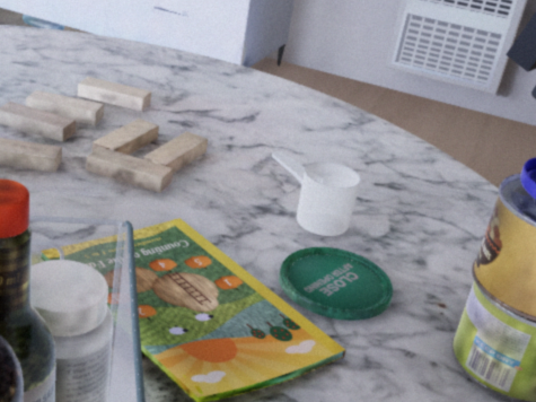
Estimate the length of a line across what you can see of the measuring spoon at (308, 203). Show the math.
Real size ≈ 5.9 cm
Edges: (304, 228), (317, 161)
Apparent size = √((317 - 304)² + (228 - 161)²) = 68 px
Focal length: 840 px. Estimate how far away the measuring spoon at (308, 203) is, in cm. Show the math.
Depth = focal length × real size / apparent size = 840 × 5.9 / 68 = 72.9 cm
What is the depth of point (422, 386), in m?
0.553
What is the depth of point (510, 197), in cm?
52.9
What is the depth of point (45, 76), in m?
0.945
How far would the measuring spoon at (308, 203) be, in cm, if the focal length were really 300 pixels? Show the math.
Depth = focal length × real size / apparent size = 300 × 5.9 / 68 = 26.0 cm
